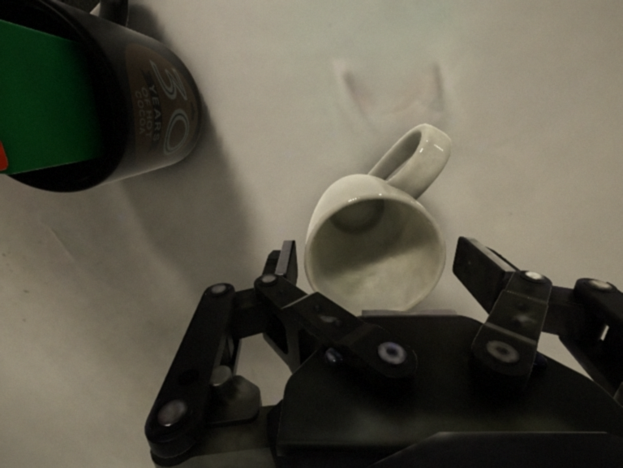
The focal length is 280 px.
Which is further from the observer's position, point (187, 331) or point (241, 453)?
point (187, 331)

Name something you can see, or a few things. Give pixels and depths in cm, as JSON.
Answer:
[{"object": "white mug", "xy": [367, 245], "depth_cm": 21.8}]

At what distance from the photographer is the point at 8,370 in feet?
1.08

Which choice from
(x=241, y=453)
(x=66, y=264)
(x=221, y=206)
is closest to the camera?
(x=241, y=453)

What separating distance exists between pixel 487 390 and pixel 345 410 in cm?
3.3

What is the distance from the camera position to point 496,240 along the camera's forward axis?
245 millimetres

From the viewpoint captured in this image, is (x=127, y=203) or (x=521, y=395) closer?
(x=521, y=395)

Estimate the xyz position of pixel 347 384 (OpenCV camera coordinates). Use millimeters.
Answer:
(9, 36, 67)

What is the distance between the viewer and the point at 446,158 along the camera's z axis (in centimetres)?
13.6

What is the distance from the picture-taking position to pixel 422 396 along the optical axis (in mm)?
64

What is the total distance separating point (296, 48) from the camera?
0.20 meters

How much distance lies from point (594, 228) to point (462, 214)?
0.364 feet

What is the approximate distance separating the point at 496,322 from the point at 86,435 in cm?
51.8

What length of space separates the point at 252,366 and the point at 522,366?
0.30 m

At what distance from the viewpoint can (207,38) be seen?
0.19m

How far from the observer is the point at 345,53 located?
7.67 inches

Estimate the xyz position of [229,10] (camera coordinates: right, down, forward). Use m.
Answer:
(-0.054, -0.148, 0.188)

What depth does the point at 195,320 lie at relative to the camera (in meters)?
0.09
